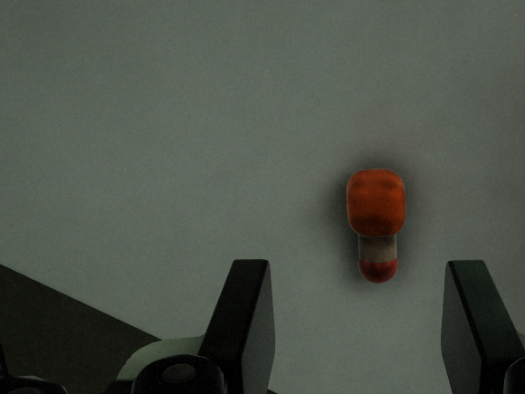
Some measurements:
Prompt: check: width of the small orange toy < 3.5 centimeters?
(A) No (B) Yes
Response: (B)

